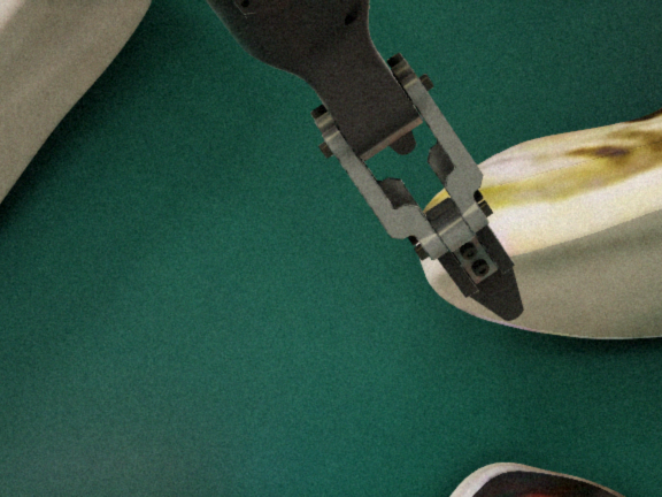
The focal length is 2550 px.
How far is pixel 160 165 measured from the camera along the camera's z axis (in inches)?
42.61

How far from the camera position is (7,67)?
1.023 m

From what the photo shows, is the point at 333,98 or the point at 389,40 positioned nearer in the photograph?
the point at 333,98

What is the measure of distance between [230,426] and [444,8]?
0.678 feet

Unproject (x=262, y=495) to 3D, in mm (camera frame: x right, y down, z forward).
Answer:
(-28, 100, 1034)

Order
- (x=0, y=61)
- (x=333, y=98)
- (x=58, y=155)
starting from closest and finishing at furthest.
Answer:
(x=333, y=98) < (x=0, y=61) < (x=58, y=155)

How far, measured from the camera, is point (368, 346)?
1.054m

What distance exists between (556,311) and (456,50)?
146 millimetres

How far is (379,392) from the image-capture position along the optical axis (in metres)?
1.047

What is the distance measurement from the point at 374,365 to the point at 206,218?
0.314ft

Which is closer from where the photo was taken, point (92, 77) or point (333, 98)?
point (333, 98)

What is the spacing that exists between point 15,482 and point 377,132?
29.1cm

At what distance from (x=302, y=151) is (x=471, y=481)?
0.547 ft

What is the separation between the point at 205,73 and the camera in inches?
43.14

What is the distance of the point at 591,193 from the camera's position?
0.966 m

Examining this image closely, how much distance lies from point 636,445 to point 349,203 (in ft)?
0.517

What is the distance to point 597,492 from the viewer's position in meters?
0.938

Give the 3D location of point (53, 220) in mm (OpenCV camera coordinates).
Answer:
(-117, -12, 1075)

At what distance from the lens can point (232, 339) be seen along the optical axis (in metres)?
1.056

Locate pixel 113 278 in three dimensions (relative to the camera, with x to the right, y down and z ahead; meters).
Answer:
(-0.091, 0.013, 1.066)

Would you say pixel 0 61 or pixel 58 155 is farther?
pixel 58 155

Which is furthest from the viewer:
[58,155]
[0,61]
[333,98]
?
[58,155]

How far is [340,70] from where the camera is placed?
0.823m
